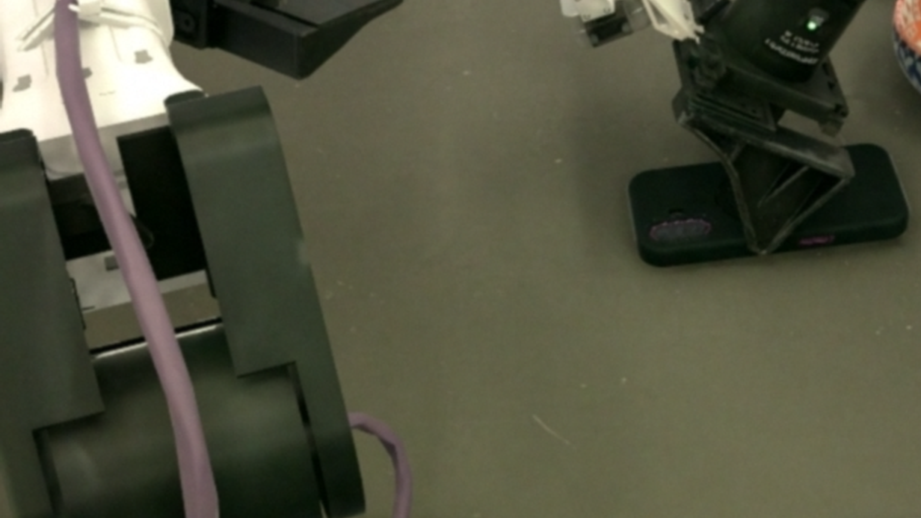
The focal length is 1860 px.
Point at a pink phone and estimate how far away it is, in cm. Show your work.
Position in the image: (675, 228)
Endpoints: (649, 233), (709, 226)
Size in the image = sqrt((709 - 649)**2 + (233 - 226)**2) = 60 px
Physical size ~ 3.3 cm
Distance = focal length * physical size / size in the image = 1860 * 3.3 / 60 = 102.3 cm
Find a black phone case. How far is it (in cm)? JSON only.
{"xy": [716, 204], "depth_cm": 103.9}
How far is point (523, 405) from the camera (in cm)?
95.2
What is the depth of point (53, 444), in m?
0.486
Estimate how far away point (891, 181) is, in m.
1.040
